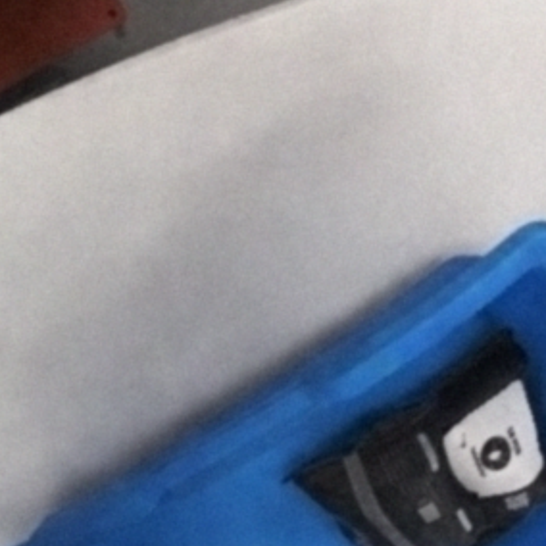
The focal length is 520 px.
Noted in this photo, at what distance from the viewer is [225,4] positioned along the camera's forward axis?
2.980ft

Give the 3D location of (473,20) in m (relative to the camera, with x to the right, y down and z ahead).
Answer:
(0.111, -0.127, 0.238)

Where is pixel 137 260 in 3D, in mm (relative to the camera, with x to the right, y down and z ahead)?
(-63, -6, 234)

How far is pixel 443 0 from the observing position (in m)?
0.23

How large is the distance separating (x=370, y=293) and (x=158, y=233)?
109 millimetres

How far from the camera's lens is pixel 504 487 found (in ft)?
0.86

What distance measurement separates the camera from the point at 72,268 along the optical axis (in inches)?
9.03

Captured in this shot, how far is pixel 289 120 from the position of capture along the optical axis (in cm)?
23.2

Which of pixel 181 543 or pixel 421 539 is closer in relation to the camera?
pixel 421 539

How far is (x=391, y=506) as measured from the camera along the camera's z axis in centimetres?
24.1

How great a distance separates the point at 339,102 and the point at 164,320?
5.21 inches

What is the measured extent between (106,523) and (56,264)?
0.395 feet

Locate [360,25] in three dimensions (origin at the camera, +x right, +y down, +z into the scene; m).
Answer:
(0.046, -0.116, 0.228)

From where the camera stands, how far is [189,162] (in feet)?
0.75

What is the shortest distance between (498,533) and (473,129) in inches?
9.40

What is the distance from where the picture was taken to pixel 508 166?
0.855ft

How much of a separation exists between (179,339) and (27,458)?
111 millimetres

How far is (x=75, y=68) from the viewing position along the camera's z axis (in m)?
0.88

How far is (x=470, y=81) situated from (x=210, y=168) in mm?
143
